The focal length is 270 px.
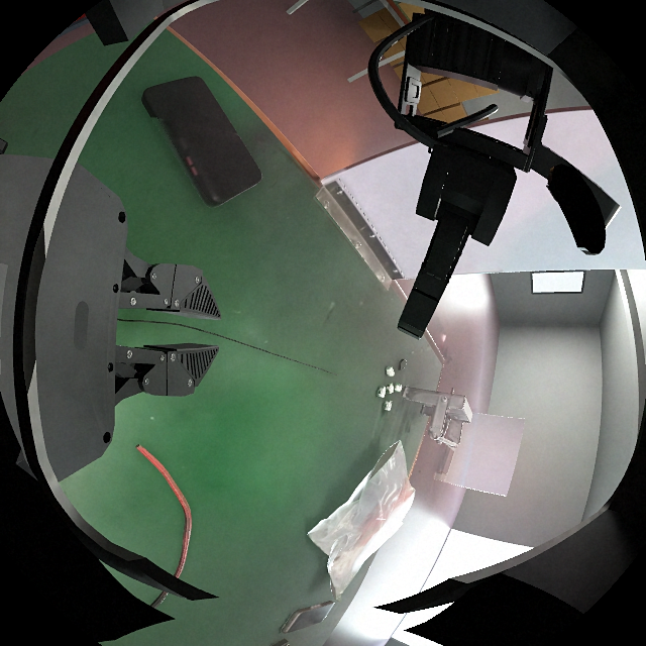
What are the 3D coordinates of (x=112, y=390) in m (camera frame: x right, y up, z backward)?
(-0.066, -0.021, -0.064)

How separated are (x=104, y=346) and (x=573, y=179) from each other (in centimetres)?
9.7

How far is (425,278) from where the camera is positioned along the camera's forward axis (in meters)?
0.196

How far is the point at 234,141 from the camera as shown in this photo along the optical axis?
23.9 cm

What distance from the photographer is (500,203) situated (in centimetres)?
12.3

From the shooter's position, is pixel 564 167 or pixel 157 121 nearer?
pixel 564 167

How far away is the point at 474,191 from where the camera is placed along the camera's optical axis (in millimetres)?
129

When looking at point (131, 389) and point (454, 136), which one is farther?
point (454, 136)

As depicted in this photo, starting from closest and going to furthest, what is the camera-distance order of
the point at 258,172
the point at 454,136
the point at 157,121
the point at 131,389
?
the point at 131,389, the point at 454,136, the point at 157,121, the point at 258,172

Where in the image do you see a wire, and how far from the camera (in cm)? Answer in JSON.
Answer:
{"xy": [177, 493], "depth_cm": 20.6}

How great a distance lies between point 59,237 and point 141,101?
272 millimetres

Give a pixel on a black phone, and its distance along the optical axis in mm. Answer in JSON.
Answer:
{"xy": [316, 616], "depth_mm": 336}

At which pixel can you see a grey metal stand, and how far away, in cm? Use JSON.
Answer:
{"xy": [446, 406], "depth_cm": 47.3}

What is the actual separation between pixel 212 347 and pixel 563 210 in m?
0.201

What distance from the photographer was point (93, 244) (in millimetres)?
53

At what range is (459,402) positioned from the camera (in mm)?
464

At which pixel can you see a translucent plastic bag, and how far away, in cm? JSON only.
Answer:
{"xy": [395, 496], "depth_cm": 38.5}

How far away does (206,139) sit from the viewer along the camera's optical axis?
0.216m

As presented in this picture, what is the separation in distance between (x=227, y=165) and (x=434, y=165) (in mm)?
209

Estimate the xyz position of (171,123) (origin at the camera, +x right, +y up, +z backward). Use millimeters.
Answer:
(-150, 197, -185)

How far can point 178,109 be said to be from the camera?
0.612 feet
